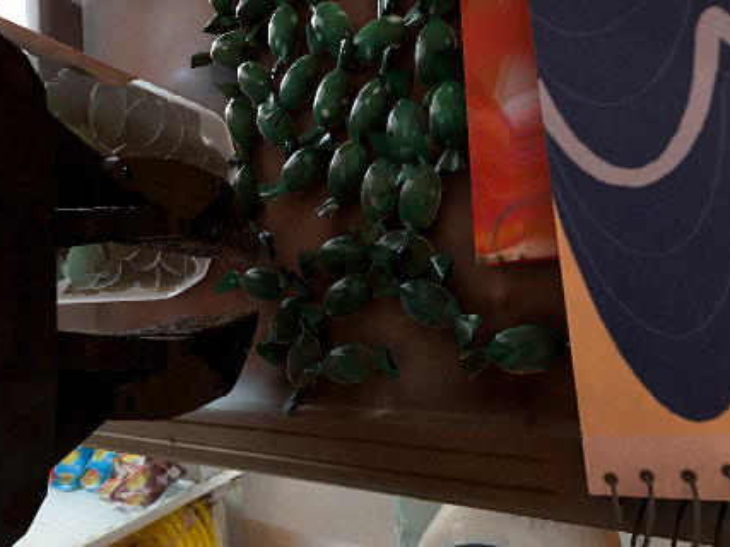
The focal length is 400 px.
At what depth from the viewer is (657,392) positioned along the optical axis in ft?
0.314

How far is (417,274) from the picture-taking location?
0.574 ft

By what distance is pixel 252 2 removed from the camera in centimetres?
21.1

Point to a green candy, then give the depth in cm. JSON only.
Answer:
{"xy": [257, 284], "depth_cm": 20.6}

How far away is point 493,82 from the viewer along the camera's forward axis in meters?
0.139

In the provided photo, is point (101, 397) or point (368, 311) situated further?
point (368, 311)

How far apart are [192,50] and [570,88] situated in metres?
0.233

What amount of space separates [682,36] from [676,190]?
0.123 feet

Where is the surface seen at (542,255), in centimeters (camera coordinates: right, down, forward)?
(5.9, -0.6, 13.0)

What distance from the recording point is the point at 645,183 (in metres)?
0.098

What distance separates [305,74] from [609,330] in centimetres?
17.0

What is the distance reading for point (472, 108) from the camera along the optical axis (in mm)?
142

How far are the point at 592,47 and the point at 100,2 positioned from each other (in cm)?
34.9

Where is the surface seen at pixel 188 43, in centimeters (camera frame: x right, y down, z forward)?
(-10.7, -14.1, 25.4)

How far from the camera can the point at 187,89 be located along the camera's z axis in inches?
10.01

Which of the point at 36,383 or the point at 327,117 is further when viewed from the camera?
the point at 327,117

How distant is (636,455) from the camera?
98 millimetres

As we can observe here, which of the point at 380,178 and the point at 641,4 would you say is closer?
the point at 641,4
